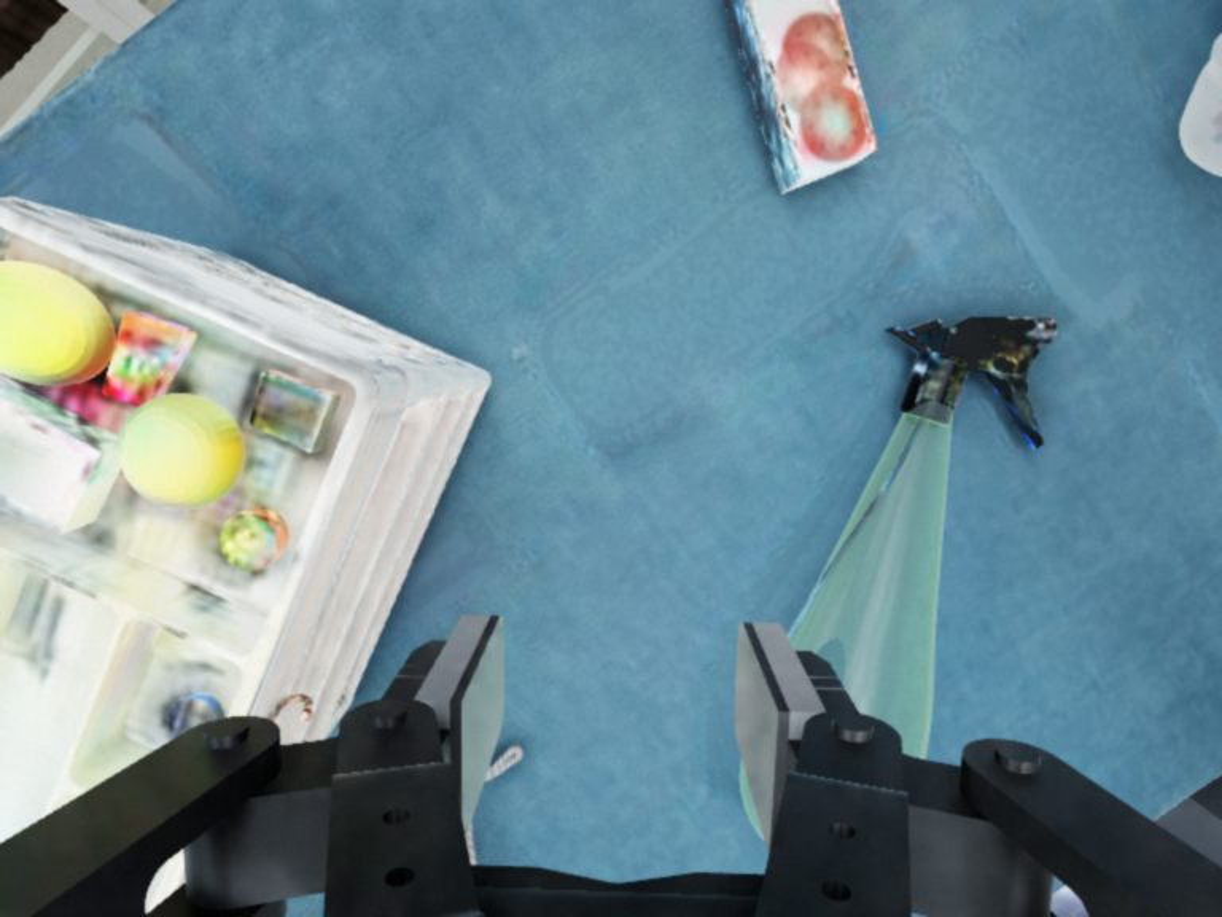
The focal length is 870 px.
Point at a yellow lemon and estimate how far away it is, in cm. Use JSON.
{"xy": [182, 451], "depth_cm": 24.0}
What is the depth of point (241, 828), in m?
0.102
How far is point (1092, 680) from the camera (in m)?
0.514
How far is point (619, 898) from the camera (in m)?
0.081
